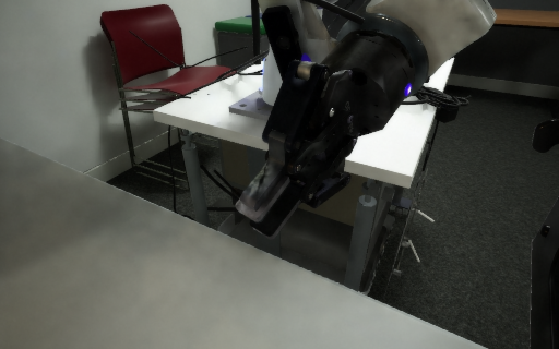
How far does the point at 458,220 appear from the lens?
156.9 cm

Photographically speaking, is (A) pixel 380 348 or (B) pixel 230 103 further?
(B) pixel 230 103

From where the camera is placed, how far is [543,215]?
1.601 metres

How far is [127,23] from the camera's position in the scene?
1.651m

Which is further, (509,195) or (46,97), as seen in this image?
(509,195)

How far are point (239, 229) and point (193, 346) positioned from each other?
1095 millimetres

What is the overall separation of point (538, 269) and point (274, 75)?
609 mm

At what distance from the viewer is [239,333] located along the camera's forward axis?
0.152m

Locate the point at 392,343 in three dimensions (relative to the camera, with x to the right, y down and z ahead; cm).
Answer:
(5.2, 7.8, 14.8)

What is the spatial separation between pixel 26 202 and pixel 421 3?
1.046ft

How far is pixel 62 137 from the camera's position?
160.1 cm

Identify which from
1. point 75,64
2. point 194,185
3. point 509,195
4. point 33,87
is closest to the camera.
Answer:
point 194,185

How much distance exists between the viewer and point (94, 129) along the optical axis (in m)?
1.731

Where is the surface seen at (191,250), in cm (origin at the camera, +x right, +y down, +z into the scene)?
(-5.4, 4.6, 19.7)

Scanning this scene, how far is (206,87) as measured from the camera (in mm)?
909

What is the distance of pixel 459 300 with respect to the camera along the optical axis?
119.6 centimetres

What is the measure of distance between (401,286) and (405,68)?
1186mm
